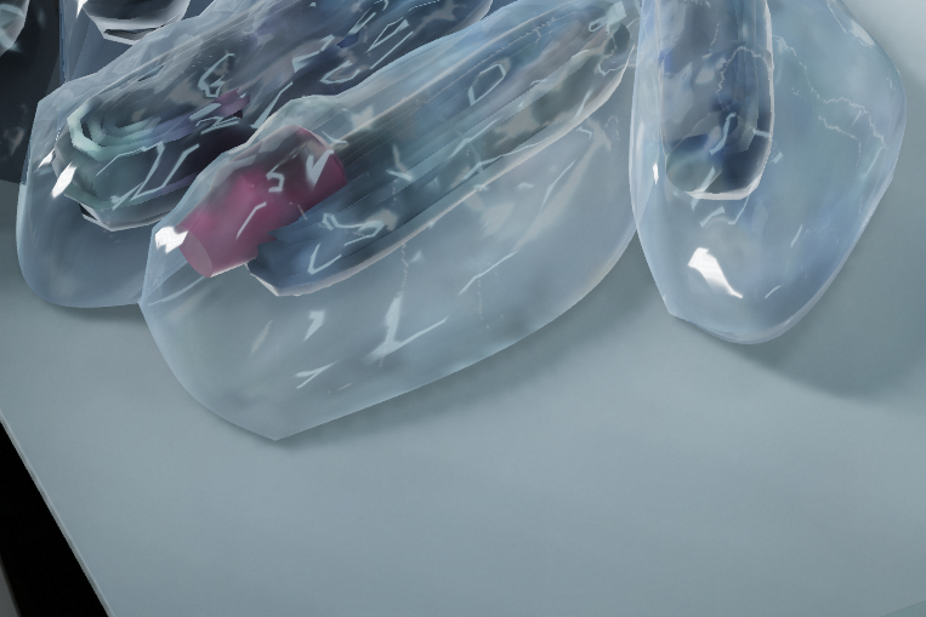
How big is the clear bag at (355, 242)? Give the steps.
Actual span ≈ 14.4 cm
Endpoints: (151, 333), (637, 119)
Span in the image = √((637 - 151)² + (333 - 119)²) = 531 px
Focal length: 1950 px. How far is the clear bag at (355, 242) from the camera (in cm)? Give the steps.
Distance = focal length × actual span / span in the image = 1950 × 14.4 / 531 = 52.9 cm
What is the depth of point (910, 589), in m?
0.449
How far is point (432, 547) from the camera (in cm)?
46.4
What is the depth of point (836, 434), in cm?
48.0
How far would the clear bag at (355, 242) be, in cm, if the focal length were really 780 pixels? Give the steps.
Distance = focal length × actual span / span in the image = 780 × 14.4 / 531 = 21.2 cm
